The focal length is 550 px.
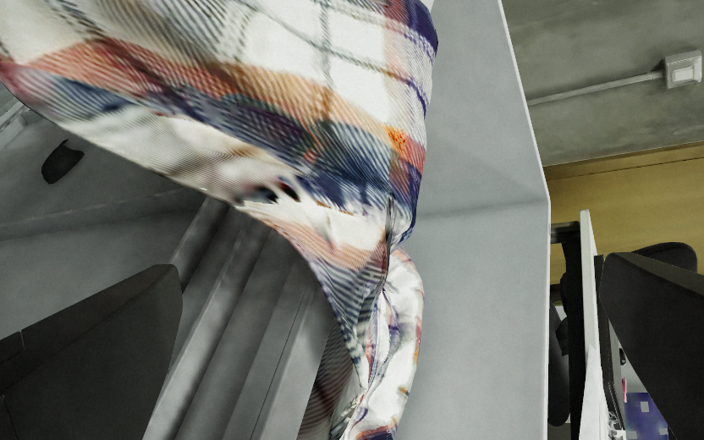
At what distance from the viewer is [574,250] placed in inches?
57.19

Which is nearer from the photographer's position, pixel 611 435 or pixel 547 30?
pixel 611 435

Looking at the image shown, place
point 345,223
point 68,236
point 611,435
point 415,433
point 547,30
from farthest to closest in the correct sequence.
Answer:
1. point 547,30
2. point 611,435
3. point 415,433
4. point 68,236
5. point 345,223

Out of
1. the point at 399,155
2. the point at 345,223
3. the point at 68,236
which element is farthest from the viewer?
the point at 68,236

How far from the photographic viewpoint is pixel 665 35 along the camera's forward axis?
1.660 m

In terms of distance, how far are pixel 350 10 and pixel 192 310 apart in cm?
14.3

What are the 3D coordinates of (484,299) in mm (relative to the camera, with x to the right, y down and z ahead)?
(147, 90, 618)

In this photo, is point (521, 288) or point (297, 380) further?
point (521, 288)

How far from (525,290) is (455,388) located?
0.136 meters

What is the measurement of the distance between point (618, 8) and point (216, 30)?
175.1 centimetres

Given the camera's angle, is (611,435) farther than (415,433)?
Yes

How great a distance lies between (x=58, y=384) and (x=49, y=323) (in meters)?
0.013

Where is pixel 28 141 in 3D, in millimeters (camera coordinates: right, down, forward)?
(-286, -69, 474)

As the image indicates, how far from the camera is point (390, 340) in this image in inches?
20.58

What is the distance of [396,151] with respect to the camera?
20.3cm

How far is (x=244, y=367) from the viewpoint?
17.5cm

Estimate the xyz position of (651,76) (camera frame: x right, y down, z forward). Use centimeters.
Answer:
(91.4, -43.8, 173.2)

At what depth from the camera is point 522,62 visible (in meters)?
1.819

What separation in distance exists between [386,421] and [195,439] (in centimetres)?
36.3

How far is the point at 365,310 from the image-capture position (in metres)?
0.168

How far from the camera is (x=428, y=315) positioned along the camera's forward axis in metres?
0.633

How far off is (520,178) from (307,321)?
0.560m

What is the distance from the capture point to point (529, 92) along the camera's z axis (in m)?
1.890
